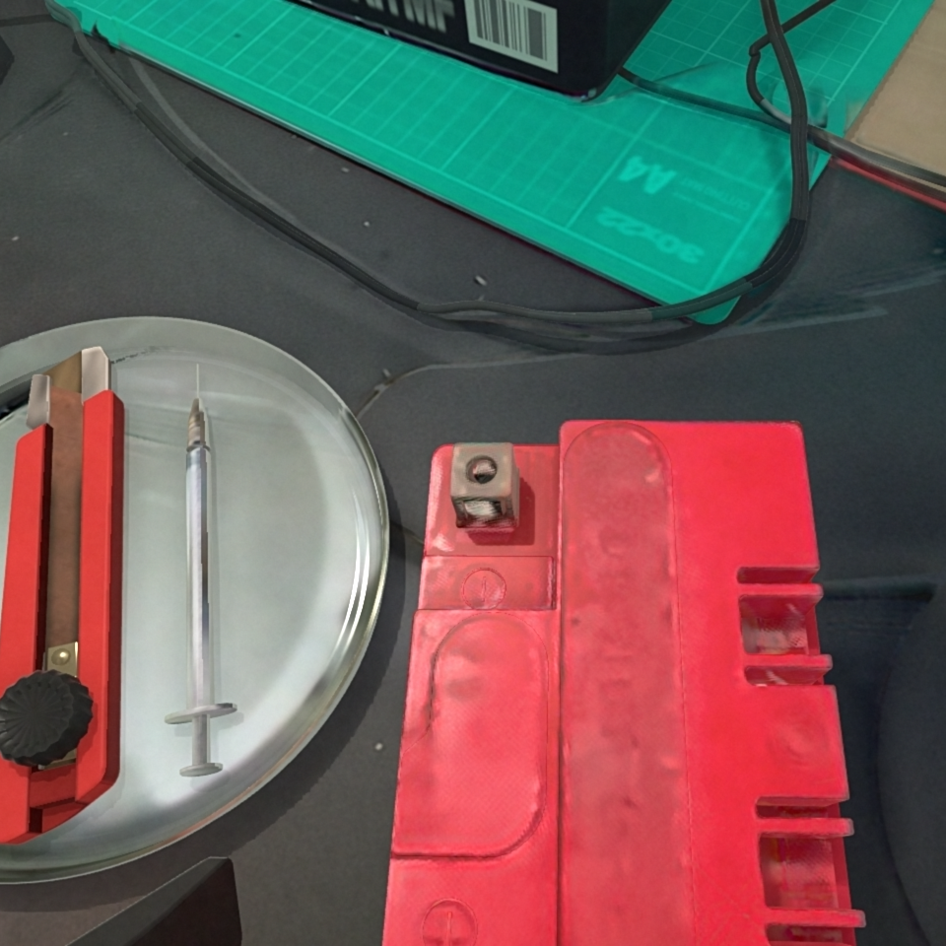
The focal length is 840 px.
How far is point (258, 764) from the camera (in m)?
0.206
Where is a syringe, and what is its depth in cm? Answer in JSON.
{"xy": [200, 647], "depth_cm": 21.1}
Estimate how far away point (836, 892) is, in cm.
12.7
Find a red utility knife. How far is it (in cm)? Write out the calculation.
Position in the image: (63, 588)
Edge pixels: (50, 830), (56, 364)
Apparent size = √((56 - 50)² + (830 - 364)²) = 466 px
Actual size ≈ 13.2 cm
Distance from the camera = focal length × actual size / apparent size = 840 × 13.2 / 466 = 23.8 cm
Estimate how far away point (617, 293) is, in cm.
26.8
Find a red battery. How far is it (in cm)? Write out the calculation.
Position in the image: (741, 675)
Edge pixels: (683, 690), (827, 671)
Apparent size = √((827 - 683)² + (690 - 671)²) = 145 px
Actual size ≈ 2.4 cm
Distance from the camera = focal length × actual size / apparent size = 840 × 2.4 / 145 = 13.9 cm
